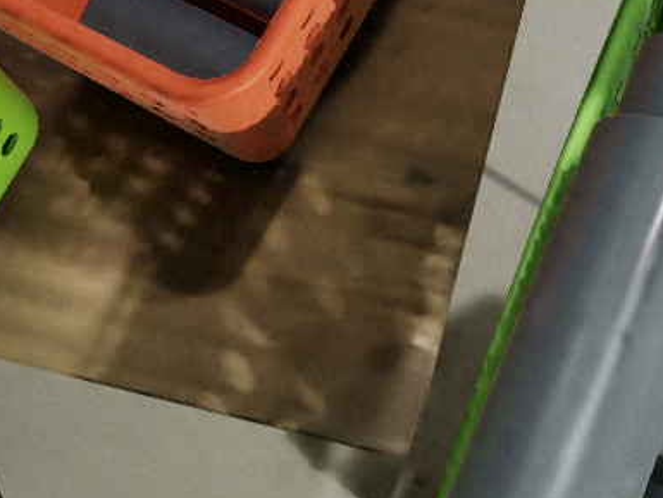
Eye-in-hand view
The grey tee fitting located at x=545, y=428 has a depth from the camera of 23.1 centimetres.
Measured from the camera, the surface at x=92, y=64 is 31.9 centimetres away.
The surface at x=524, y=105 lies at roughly 58.6 centimetres from the camera.
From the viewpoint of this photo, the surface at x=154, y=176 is 36.0 centimetres away.
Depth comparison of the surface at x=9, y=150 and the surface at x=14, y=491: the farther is the surface at x=14, y=491.
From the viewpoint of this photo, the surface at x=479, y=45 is 36.1 centimetres away.
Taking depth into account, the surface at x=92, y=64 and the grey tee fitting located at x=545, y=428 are 16.5 centimetres apart.
